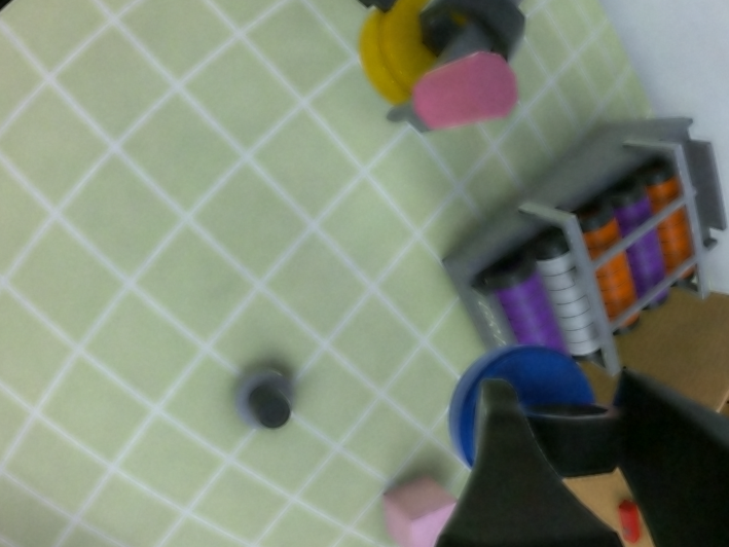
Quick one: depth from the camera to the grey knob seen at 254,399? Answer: ~208 millimetres
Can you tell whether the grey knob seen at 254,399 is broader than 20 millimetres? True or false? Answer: true
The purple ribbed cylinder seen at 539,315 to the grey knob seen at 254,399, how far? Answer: ~153 millimetres
